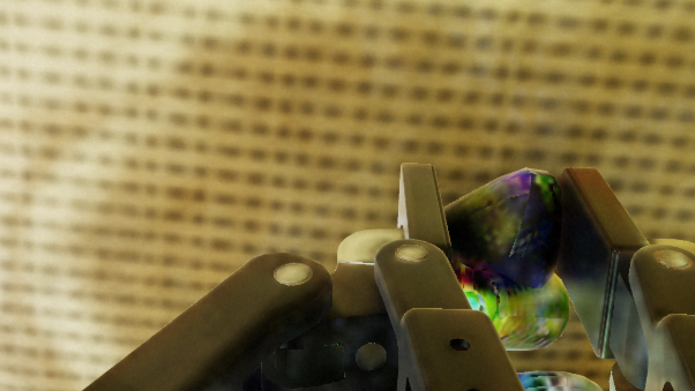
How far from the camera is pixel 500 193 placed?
163mm

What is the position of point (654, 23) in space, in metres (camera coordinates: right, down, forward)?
(0.066, -0.037, 0.172)

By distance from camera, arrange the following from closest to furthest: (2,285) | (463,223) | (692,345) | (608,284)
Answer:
(692,345), (608,284), (463,223), (2,285)

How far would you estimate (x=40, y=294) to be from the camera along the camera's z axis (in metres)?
0.21

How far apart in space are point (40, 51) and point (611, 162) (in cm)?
13.2

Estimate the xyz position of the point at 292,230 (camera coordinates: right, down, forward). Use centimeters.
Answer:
(-1.3, 0.8, 19.6)

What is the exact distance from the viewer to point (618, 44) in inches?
6.84

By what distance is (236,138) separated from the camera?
0.19 meters

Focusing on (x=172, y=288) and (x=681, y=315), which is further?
(x=172, y=288)

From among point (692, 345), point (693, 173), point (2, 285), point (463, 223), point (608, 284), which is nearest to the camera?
point (692, 345)

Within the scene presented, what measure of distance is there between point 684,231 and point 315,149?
0.09 m

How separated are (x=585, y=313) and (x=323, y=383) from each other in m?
0.05

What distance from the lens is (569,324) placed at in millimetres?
207

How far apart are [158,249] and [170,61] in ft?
0.16

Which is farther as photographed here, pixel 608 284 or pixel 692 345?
pixel 608 284

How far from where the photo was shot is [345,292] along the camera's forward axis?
12.6 cm

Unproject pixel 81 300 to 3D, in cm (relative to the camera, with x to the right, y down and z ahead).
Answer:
(-6.7, 2.6, 20.8)

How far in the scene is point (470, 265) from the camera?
16.4cm

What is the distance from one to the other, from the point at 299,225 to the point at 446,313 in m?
0.10

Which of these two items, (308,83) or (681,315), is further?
(308,83)

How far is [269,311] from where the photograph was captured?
0.11 metres

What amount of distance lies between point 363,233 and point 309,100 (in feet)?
0.17

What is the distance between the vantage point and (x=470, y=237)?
0.16 meters
